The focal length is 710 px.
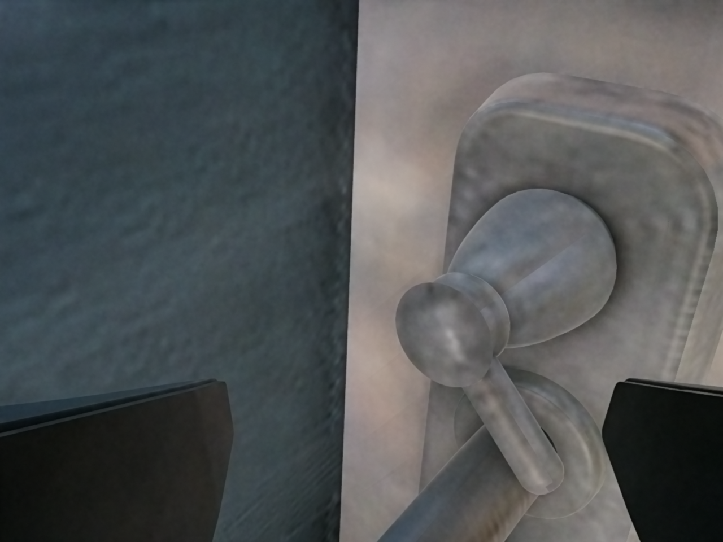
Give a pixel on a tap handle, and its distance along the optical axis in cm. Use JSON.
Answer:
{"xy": [484, 297], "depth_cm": 11.3}

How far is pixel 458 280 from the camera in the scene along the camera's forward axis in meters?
0.115

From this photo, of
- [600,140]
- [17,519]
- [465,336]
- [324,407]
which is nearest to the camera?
[17,519]

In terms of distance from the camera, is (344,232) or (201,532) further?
(344,232)

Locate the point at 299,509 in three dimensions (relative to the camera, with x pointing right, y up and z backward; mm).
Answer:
(-20, -79, -234)

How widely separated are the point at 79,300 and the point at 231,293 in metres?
0.042

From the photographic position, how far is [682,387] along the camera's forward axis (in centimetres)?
8.3

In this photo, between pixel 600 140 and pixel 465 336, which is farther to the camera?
pixel 600 140

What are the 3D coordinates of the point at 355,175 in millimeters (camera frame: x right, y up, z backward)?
(-2, 26, -191)

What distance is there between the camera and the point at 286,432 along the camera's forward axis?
213mm

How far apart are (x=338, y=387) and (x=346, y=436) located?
0.017 metres

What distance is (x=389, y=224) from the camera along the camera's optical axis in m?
0.190

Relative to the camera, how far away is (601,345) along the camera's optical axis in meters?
0.146

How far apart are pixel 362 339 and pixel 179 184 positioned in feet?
0.270

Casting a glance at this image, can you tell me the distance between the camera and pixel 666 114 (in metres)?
0.130

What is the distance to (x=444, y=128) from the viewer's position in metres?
0.169

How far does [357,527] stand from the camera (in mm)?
245
